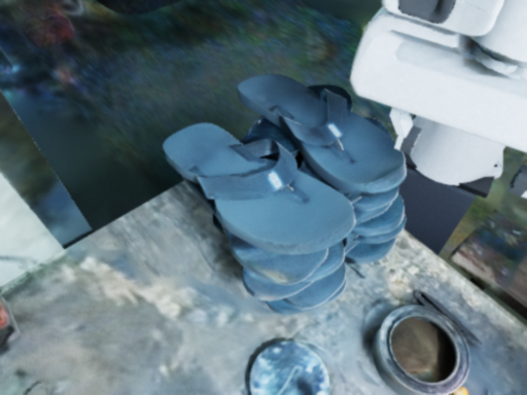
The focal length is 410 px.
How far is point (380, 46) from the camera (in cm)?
27.6
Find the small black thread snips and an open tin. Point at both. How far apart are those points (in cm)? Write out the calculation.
Small black thread snips: at (430, 300), depth: about 57.2 cm
Open tin: at (401, 345), depth: about 53.7 cm
Offset across the image: about 7.2 cm
Depth offset = 57.2 - 53.7 = 3.5 cm
Distance = sqrt(offset across the image^2 + depth offset^2) = sqrt(7.2^2 + 3.5^2) = 8.0 cm
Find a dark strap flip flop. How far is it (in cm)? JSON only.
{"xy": [289, 209], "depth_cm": 43.7}
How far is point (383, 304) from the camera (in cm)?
57.9
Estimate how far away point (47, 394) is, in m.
0.511
